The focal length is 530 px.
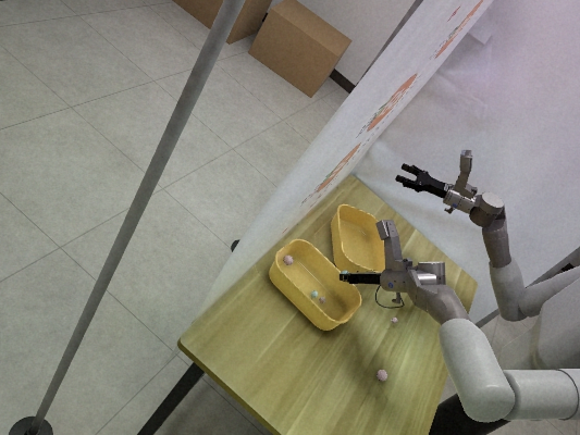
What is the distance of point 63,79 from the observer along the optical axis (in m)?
2.635

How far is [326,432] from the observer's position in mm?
1157

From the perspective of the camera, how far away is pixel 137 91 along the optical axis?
2865 mm

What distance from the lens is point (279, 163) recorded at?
3077 millimetres

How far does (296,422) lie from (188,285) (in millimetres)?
1143

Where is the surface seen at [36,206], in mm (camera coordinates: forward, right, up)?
(2073, -990, 45)

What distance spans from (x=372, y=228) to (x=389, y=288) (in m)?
0.462

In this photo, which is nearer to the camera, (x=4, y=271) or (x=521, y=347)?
(x=521, y=347)

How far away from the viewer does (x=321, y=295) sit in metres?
1.427

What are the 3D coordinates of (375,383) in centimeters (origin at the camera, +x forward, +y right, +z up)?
(131.9, 21.5, -41.5)

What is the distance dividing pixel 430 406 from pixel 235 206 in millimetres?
1535

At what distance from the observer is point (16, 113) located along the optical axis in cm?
233.8

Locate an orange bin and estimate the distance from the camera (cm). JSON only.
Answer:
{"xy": [308, 265], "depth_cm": 146.4}

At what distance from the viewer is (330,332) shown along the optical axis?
1357mm

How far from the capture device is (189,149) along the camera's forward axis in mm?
2762

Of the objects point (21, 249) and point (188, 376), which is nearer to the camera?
point (188, 376)

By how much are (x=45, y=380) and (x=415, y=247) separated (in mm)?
1275
